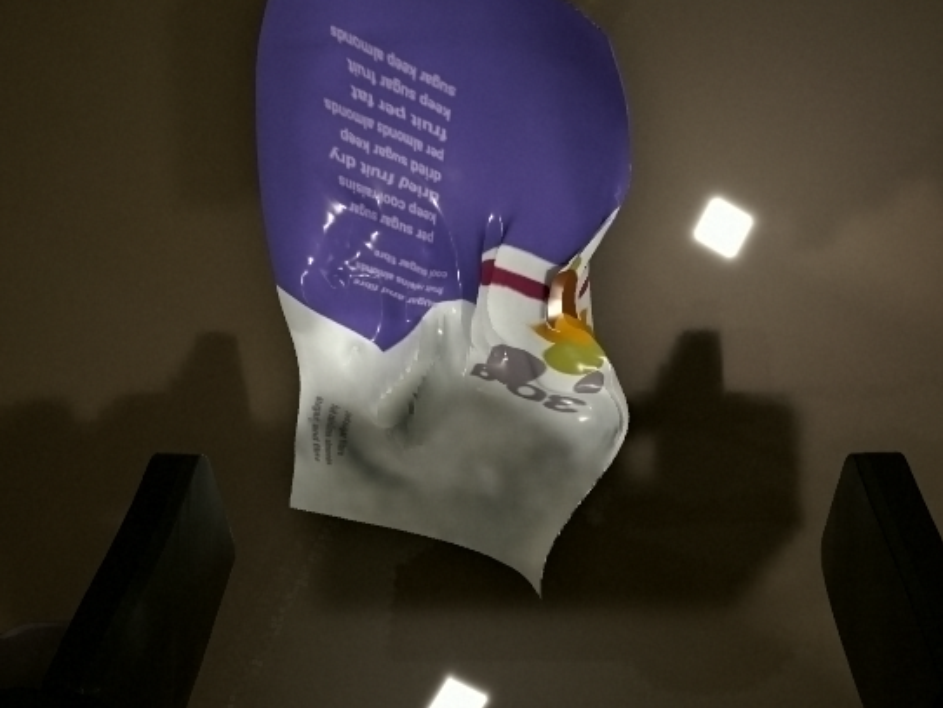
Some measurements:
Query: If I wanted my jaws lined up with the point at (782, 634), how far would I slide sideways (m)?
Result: 0.053 meters to the right.
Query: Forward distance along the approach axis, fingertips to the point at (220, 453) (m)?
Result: Approx. 0.034 meters.
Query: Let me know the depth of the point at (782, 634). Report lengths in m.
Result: Approx. 0.200 meters.
